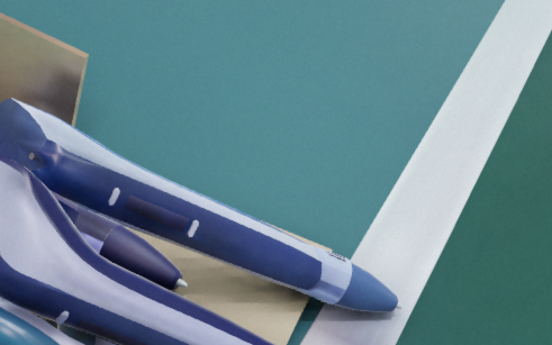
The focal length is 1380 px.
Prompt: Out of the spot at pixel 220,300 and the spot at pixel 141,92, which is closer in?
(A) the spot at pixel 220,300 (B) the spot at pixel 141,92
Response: (A)

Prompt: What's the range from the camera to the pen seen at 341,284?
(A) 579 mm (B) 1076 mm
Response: (A)

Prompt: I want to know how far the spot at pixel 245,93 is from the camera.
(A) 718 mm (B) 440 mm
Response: (A)

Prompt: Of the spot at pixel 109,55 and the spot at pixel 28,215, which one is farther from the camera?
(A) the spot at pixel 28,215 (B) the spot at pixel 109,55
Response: (B)

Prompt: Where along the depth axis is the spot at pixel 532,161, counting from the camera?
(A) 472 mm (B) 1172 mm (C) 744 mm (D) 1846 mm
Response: (C)

